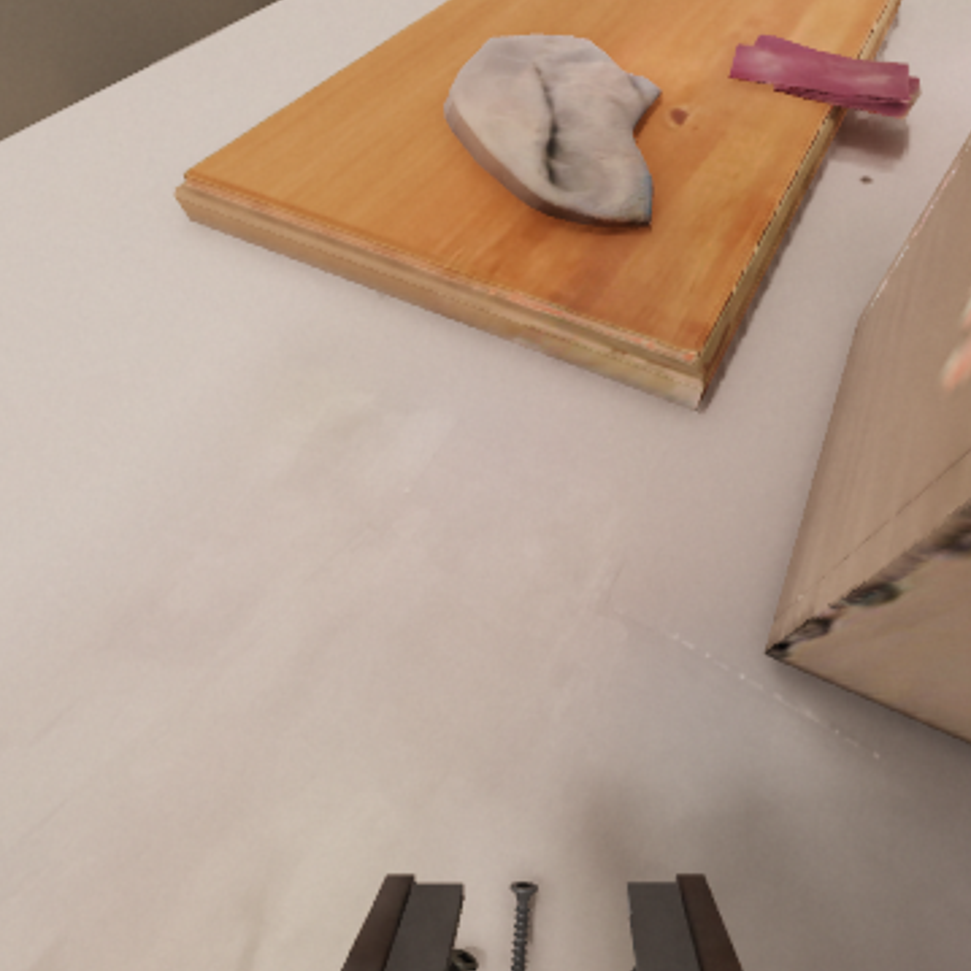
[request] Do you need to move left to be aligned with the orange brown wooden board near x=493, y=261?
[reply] yes
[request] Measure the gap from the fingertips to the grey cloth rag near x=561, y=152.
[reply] around 28.7 centimeters
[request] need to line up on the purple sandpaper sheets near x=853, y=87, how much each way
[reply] right: 16.4 centimeters; up: 26.4 centimeters
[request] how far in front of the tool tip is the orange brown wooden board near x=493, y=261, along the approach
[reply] around 17.2 centimeters
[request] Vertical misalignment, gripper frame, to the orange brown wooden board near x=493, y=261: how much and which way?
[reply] up: 14.9 centimeters
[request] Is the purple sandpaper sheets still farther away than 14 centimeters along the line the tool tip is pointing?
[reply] yes
